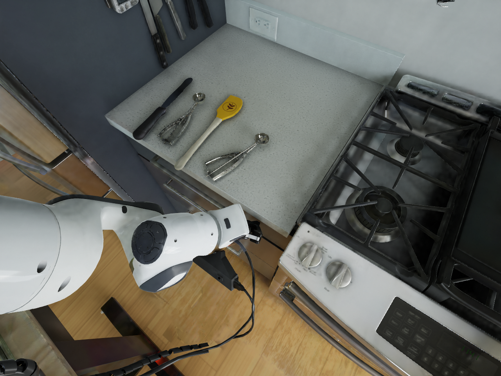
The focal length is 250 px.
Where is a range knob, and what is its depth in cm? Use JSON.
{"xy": [310, 255], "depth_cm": 51.5}
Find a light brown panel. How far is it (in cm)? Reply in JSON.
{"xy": [27, 129], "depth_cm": 63.6}
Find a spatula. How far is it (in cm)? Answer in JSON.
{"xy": [224, 108], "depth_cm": 76.7}
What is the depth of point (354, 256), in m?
0.527
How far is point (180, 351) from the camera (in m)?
0.521
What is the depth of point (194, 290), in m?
1.368
